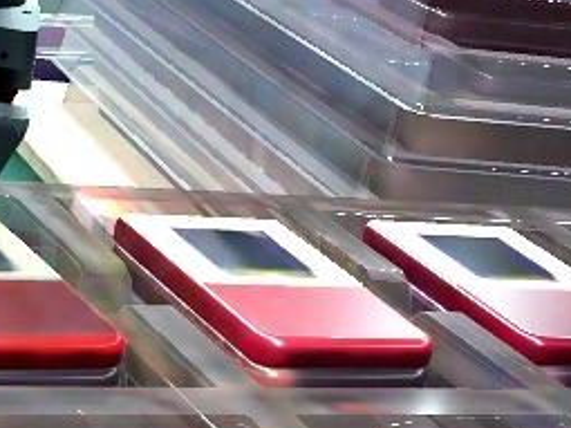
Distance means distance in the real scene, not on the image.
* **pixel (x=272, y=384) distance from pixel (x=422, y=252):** 4.3 in.
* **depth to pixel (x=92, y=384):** 21.7 in.
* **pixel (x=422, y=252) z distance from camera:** 26.4 in.
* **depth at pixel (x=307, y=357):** 22.7 in.
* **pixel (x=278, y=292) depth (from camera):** 24.0 in.
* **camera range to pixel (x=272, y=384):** 22.6 in.
